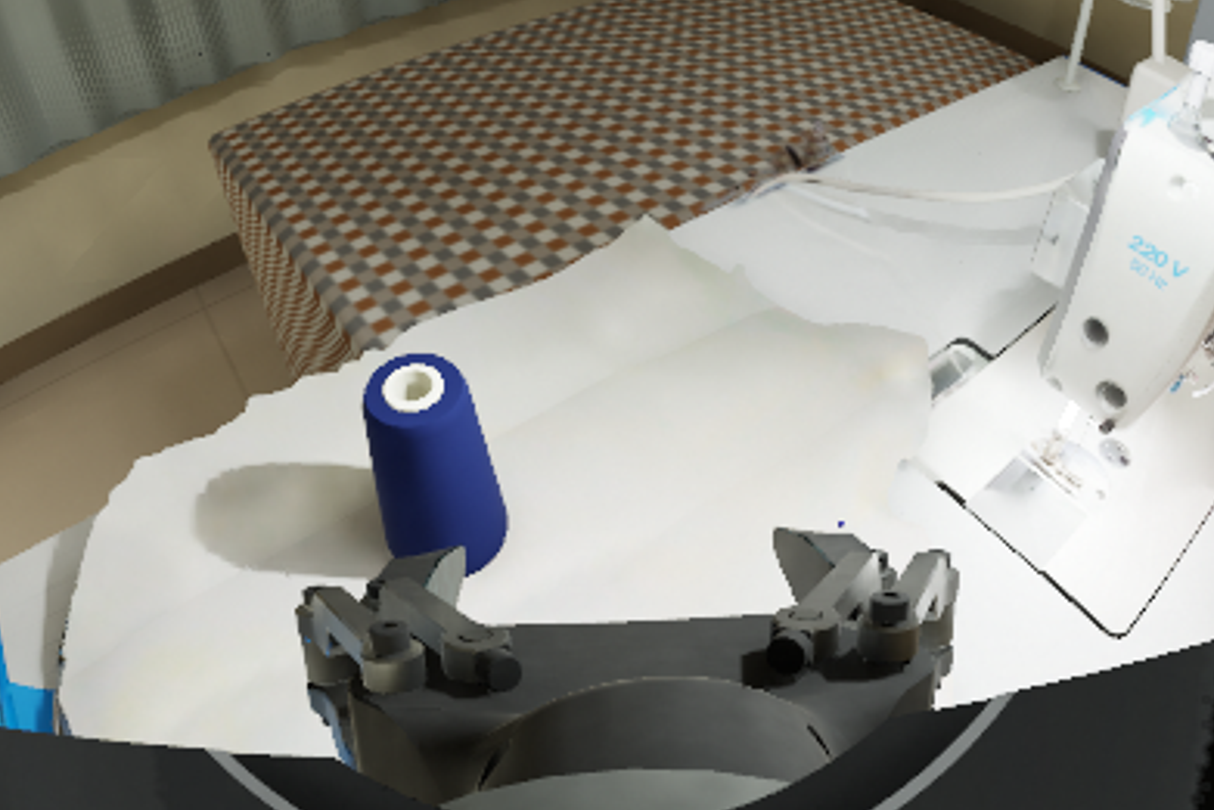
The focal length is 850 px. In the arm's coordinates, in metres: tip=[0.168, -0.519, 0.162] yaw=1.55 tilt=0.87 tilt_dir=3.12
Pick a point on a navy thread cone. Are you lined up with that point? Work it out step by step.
Navy thread cone: at (414, 457)
Spot straight below the gripper: (617, 740)
Error right in the image ~ -0.076 m
Error up in the image ~ 0.074 m
Image right, in the arm's axes = (cos(yaw), sin(yaw)) = (cos(1.55), sin(1.55)) = (0.021, 1.000)
Image up, in the arm's axes = (-sin(yaw), cos(yaw)) = (-1.000, 0.021)
Move = error right * image right + error up * image up = -0.076 * (0.021, 1.000) + 0.074 * (-1.000, 0.021) = (-0.076, -0.074) m
Goal = tip + move = (0.168, -0.519) + (-0.076, -0.074) = (0.092, -0.593) m
Length of the move = sqrt((-0.076)**2 + (-0.074)**2) = 0.106 m
Lined up (within 0.02 m)? 0.106 >= 0.02, so no
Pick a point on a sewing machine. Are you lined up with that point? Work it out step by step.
Sewing machine: at (1150, 330)
Spot straight below the gripper: (617, 740)
Error right in the image ~ 0.256 m
Error up in the image ~ 0.105 m
Image right, in the arm's axes = (cos(yaw), sin(yaw)) = (cos(1.55), sin(1.55)) = (0.021, 1.000)
Image up, in the arm's axes = (-sin(yaw), cos(yaw)) = (-1.000, 0.021)
Move = error right * image right + error up * image up = 0.256 * (0.021, 1.000) + 0.105 * (-1.000, 0.021) = (-0.100, 0.258) m
Goal = tip + move = (0.168, -0.519) + (-0.100, 0.258) = (0.068, -0.261) m
Length of the move = sqrt((-0.100)**2 + 0.258**2) = 0.277 m
Lined up (within 0.02 m)? 0.277 >= 0.02, so no
